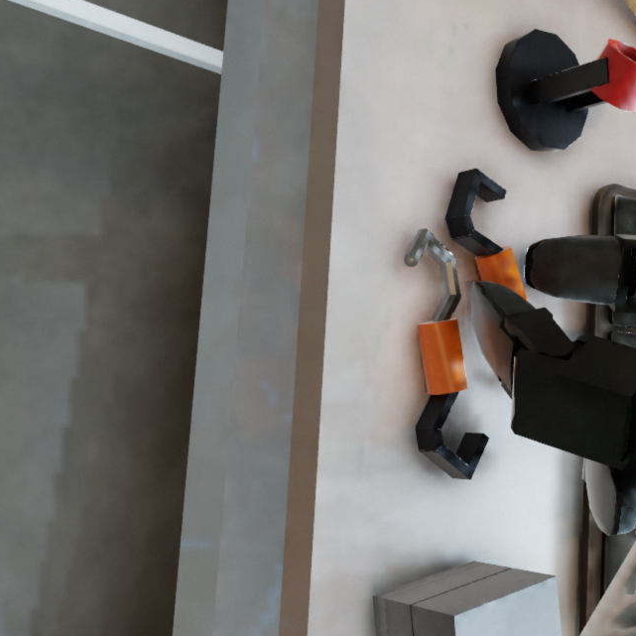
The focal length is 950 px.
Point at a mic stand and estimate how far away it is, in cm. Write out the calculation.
Location: (557, 119)
Endpoints: (502, 112), (632, 46)
Apparent span = √((632 - 502)² + (112 - 46)²) = 146 px
Real span ≈ 5.1 cm
Depth = focal length · real span / apparent span = 950 · 5.1 / 146 = 33.2 cm
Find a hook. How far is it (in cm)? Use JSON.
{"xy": [445, 363], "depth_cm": 30.4}
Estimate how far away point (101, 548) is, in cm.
97.7
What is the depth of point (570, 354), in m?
0.27
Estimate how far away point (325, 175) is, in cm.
29.8
